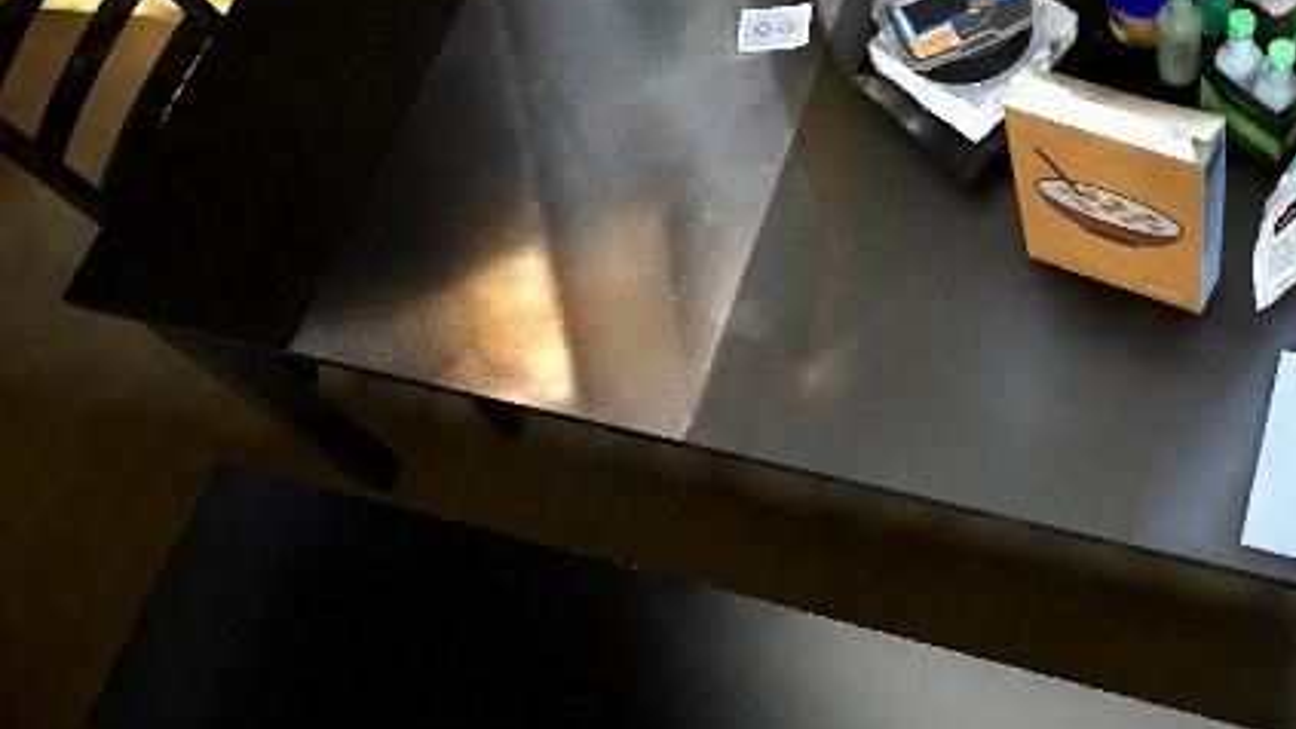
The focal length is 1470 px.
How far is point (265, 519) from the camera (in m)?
1.997
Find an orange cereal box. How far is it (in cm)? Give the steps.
Location: (1113, 194)
Edges: (1011, 163), (1221, 216)
Size in pixels = sqrt((1221 - 1011)^2 + (216 - 163)^2) = 217 px
Physical size: about 20.3 cm
Depth = focal length * physical size / size in pixels = 1470 * 20.3 / 217 = 137.5 cm
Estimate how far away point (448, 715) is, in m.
1.801
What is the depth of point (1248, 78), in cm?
151.2
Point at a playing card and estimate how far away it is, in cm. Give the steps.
Location: (767, 35)
Edges: (742, 31), (808, 24)
Size in pixels = sqrt((808 - 742)^2 + (31 - 24)^2) = 66 px
Physical size: about 8.4 cm
Depth = focal length * physical size / size in pixels = 1470 * 8.4 / 66 = 187.1 cm
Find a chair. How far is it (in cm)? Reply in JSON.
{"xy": [200, 26], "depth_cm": 231.1}
